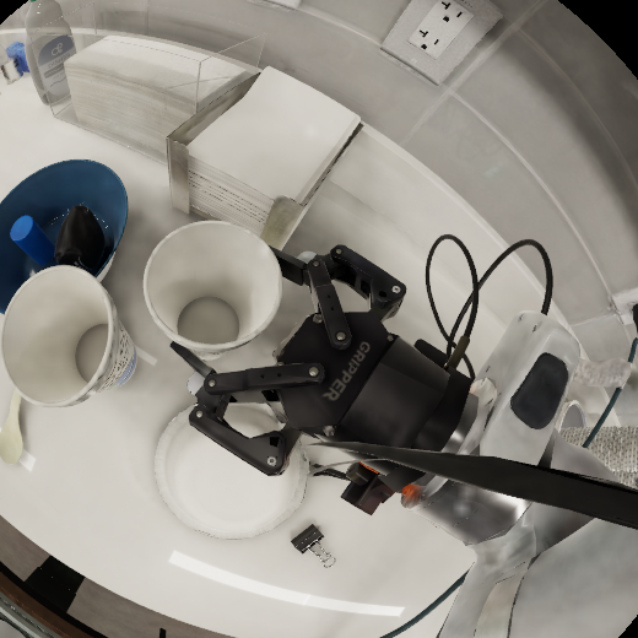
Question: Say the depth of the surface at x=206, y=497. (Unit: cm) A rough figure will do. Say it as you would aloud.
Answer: twenty-one centimetres

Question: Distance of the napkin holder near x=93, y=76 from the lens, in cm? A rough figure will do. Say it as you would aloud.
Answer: twenty centimetres

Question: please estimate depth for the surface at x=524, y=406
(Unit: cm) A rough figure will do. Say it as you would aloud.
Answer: ten centimetres

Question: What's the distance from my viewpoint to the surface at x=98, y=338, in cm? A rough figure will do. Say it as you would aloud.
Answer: twenty-three centimetres

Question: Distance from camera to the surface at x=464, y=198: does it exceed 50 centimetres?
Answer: no

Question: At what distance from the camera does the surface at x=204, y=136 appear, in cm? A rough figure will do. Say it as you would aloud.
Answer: twenty-four centimetres

